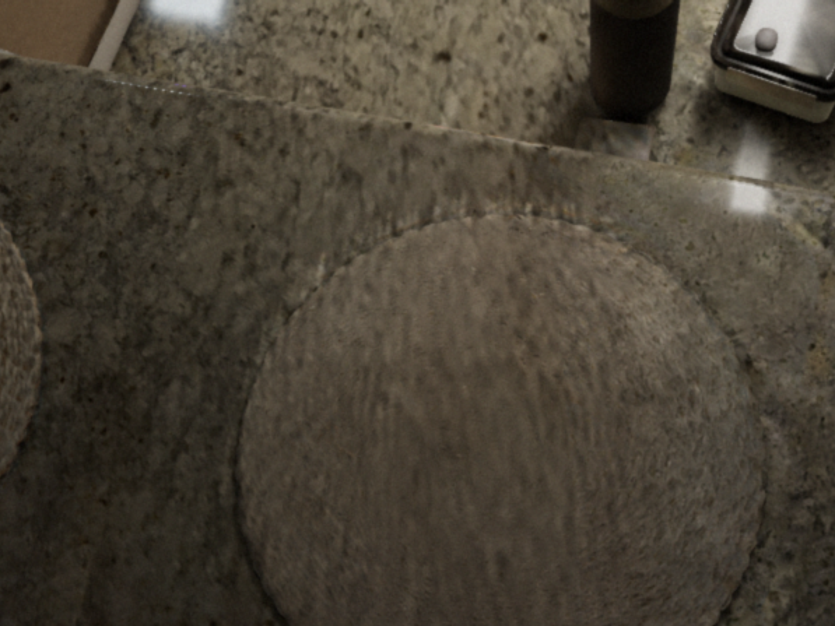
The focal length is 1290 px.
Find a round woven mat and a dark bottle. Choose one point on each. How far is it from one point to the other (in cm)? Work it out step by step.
Round woven mat: at (518, 380), depth ≈ 96.9 cm
Dark bottle: at (646, 30), depth ≈ 99.7 cm
Gap in the image plane ≈ 29.0 cm
Depth gap = 99.7 - 96.9 = 2.8 cm
Straight-line distance = √(gap in the image plane² + depth gap²) = √(29.0² + 2.8²) = 29.1 cm
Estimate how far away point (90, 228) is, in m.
1.060
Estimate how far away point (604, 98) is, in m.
1.121
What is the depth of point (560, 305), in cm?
97.9
